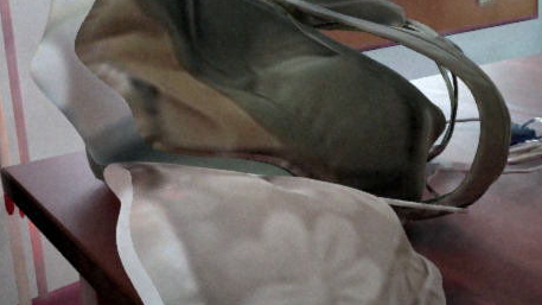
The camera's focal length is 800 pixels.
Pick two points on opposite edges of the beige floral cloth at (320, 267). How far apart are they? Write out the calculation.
True size ~ 17.5 cm
Edge pixels: (124, 267), (436, 267)
Size in pixels = 436 - 124 = 312 px
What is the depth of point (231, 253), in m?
0.40
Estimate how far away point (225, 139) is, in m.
0.48
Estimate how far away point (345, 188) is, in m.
0.46
